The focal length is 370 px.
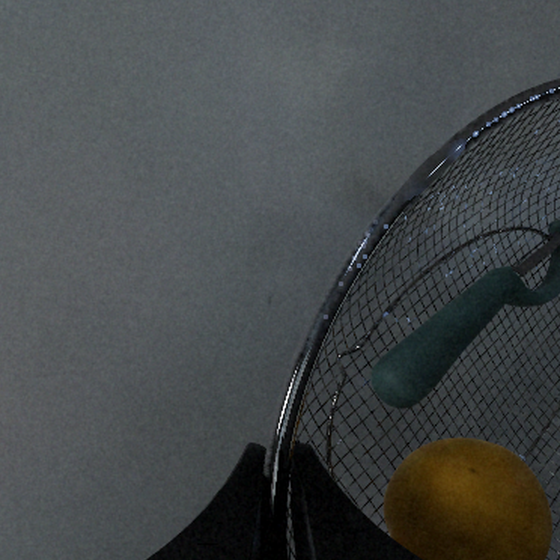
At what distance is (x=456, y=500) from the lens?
0.11 metres

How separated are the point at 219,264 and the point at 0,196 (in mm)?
105

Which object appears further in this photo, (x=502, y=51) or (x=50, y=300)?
(x=502, y=51)

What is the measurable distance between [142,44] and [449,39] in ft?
0.70

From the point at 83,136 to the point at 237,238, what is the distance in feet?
0.29

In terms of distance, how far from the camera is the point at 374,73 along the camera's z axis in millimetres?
274

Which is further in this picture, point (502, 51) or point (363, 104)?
point (502, 51)

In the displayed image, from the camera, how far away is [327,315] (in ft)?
0.31

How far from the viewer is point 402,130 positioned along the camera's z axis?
27.4cm

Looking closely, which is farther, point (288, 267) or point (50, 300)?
point (288, 267)

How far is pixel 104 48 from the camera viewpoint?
0.22 meters

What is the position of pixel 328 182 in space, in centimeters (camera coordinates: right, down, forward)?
(3.1, -5.5, 24.7)

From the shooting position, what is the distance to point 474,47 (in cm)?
30.8

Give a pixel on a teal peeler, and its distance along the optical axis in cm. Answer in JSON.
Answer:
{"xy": [452, 328], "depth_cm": 16.0}

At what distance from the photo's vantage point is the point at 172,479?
0.18m

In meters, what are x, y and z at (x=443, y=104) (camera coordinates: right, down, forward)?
(0.116, -0.116, 0.289)

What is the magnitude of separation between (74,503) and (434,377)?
7.20 inches

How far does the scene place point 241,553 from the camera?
55 millimetres
